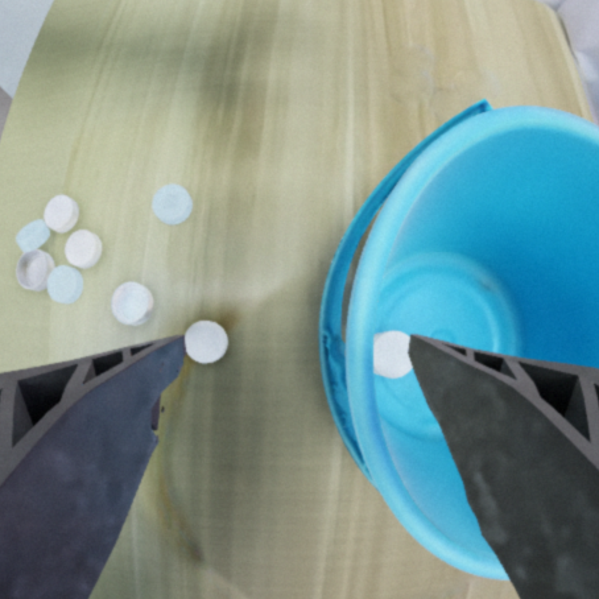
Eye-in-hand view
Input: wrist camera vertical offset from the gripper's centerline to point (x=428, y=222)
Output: 4 millimeters up
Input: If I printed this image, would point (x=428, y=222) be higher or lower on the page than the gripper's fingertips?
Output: higher
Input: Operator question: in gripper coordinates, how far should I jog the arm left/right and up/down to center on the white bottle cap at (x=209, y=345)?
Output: 63 millimeters left; 94 millimeters down
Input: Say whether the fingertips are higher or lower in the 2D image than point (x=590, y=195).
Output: lower
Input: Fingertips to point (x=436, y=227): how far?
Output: 191 millimeters
